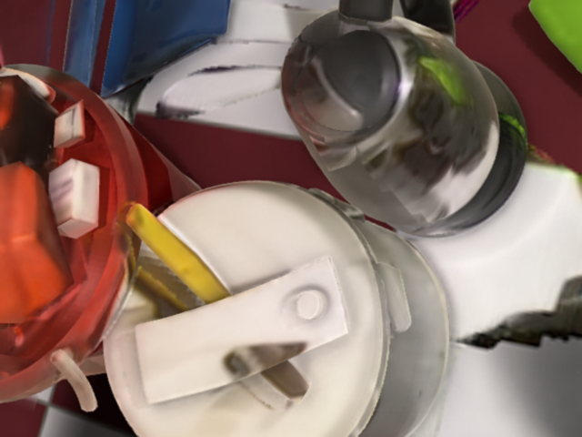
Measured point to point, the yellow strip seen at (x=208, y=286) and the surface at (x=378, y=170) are 147 millimeters apart.
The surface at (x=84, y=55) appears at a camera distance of 948 millimeters.
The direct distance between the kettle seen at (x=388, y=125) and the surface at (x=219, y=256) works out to 151 millimeters.
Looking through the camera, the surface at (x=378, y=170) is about 648 millimeters away.
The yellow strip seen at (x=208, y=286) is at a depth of 626 millimeters.
